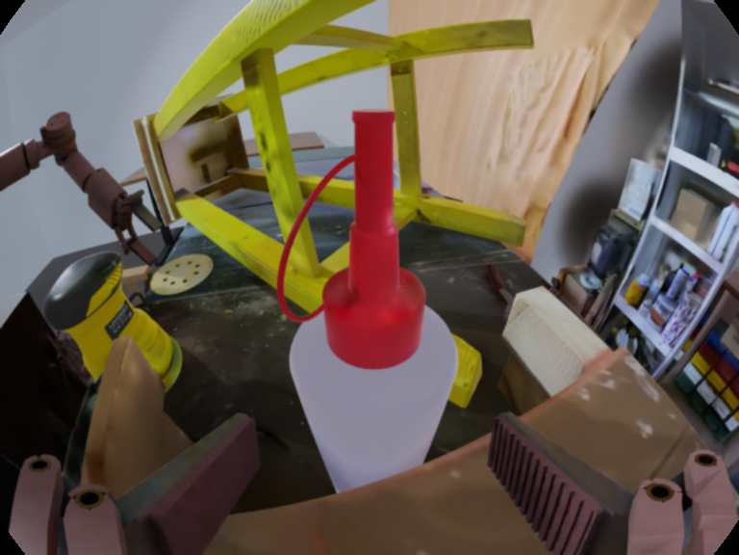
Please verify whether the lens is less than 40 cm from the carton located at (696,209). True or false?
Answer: false
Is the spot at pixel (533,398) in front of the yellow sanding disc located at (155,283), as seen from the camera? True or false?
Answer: true
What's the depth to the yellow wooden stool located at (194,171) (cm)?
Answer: about 63.9 cm
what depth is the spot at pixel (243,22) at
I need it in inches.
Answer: about 7.1 in
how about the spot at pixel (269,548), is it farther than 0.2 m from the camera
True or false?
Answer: false
